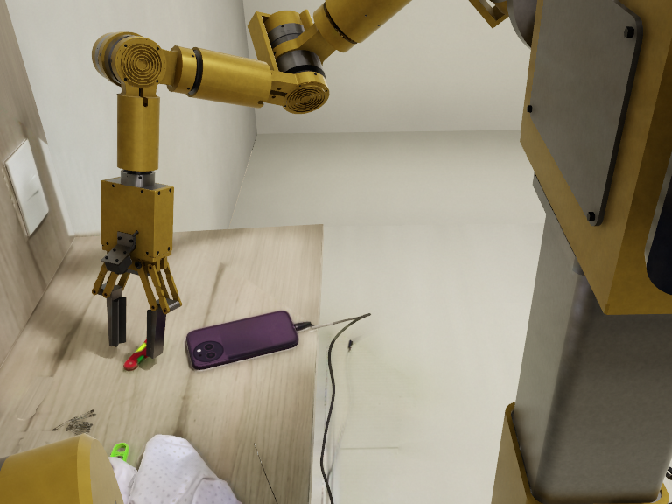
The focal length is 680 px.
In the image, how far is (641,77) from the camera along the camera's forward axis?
421 millimetres

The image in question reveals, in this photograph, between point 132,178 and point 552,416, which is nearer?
point 552,416

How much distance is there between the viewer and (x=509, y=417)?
0.852m

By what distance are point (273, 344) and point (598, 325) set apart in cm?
48.8

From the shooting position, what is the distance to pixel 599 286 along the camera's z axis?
0.502m

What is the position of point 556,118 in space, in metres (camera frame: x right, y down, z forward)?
(0.195, -0.118, 0.591)

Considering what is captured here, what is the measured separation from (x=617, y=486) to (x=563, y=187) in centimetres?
36.2

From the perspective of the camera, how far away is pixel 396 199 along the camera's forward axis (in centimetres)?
283.5

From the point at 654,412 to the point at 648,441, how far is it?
0.142 feet

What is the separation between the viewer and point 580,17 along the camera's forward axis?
524 mm

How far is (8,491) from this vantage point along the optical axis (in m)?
0.135

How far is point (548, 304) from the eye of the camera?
687 mm

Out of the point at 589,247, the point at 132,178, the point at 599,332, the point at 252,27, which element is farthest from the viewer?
the point at 252,27

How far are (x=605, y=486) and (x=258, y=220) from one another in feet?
6.971

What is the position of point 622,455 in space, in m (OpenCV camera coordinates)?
(0.301, 0.214, 0.702)

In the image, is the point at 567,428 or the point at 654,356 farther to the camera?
the point at 567,428

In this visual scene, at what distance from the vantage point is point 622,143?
0.454 metres

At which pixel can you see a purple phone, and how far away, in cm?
(279, 327), 99.0 cm
